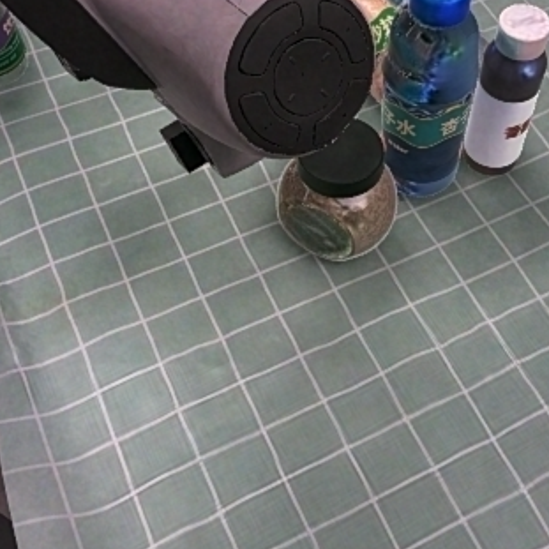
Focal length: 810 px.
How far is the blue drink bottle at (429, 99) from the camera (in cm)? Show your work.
Actual size ≈ 6.4 cm
Endpoints: (383, 91), (469, 106)
Size in the image = √((469 − 383)² + (106 − 91)²) = 87 px
Depth = focal length × actual size ÷ size in the image = 810 × 6.4 ÷ 87 = 59.6 cm
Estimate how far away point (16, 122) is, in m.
0.708
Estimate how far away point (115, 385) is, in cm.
58.4
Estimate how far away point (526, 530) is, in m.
0.541
